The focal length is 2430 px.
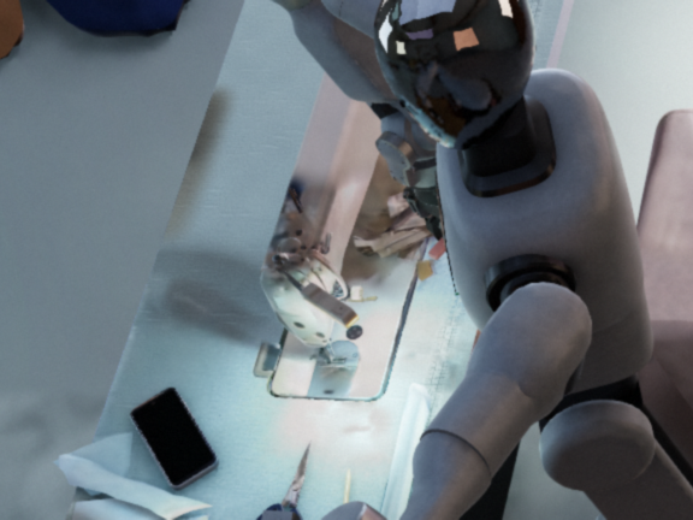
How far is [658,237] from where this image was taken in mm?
3767

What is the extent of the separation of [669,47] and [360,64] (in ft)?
5.356

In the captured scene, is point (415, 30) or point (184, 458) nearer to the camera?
point (415, 30)

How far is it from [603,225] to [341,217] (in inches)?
29.52

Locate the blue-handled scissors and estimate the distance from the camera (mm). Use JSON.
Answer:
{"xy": [291, 500], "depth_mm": 3348}

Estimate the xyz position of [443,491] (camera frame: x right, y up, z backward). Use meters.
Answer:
(0.100, -0.240, -2.519)

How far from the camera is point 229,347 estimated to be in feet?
11.675

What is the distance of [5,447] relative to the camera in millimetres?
4508

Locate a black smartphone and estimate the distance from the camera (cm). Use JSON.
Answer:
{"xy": [160, 430], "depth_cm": 348.8}

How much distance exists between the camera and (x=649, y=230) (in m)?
3.782

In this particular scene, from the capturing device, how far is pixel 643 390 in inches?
120.94

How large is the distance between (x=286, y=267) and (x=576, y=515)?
0.975 meters

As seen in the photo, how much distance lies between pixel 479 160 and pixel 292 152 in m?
1.075

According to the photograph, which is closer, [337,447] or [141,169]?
[337,447]

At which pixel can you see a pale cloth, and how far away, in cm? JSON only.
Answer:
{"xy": [87, 472], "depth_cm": 346.6}

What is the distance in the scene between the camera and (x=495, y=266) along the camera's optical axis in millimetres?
2721

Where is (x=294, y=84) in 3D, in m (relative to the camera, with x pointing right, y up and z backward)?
(-0.083, 0.277, -3.847)

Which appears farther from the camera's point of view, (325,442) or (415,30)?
(325,442)

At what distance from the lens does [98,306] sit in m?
4.653

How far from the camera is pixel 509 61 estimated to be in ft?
8.472

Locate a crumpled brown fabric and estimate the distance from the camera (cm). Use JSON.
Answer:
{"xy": [402, 246], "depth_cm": 355.4}
